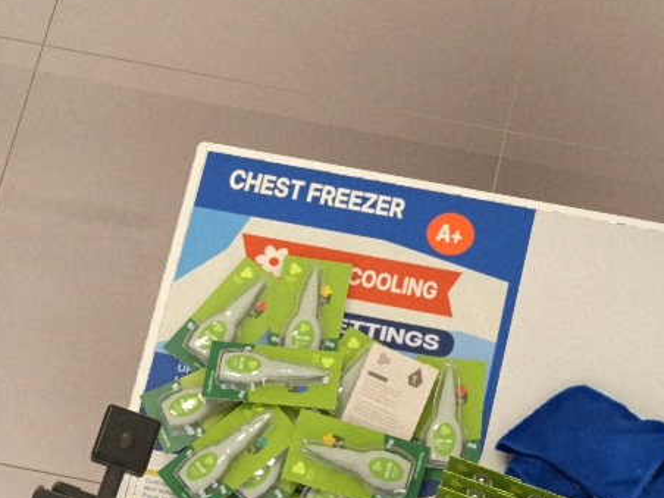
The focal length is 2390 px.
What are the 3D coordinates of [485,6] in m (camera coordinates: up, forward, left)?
(0.328, 3.227, -0.208)

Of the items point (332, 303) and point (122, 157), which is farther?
point (122, 157)

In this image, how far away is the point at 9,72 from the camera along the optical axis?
10.444 ft

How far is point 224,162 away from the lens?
2155 mm

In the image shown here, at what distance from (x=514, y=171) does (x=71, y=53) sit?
0.615 metres

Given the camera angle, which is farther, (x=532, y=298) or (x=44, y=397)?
(x=44, y=397)

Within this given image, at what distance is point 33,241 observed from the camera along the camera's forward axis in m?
3.063

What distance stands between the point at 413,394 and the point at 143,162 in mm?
1160

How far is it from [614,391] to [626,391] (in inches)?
0.40

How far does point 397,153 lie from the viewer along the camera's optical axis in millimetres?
3120

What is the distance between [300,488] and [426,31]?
1.311 metres

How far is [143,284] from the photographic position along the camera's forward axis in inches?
119.42

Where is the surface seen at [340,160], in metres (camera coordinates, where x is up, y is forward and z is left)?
(0.115, 3.116, -0.011)

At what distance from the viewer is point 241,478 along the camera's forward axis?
1988 millimetres

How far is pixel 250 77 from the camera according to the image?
317.7 cm

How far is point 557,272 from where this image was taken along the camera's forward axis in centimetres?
210.0
